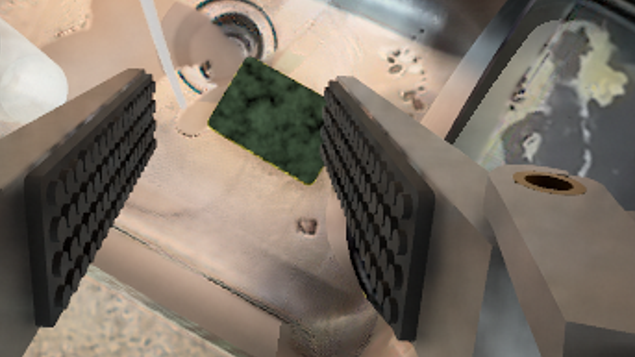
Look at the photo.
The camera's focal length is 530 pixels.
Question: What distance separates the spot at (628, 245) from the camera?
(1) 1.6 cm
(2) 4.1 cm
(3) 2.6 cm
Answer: 2

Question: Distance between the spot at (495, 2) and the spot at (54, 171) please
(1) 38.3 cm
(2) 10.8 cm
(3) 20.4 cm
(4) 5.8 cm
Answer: 1

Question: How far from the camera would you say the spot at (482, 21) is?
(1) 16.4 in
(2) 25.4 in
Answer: 1

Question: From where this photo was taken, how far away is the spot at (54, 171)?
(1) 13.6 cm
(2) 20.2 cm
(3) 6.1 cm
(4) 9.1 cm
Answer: 3

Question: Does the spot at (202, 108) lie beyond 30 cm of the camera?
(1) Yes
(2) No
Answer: 1

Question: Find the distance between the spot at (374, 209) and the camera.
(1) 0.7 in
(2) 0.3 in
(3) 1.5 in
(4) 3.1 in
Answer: 4

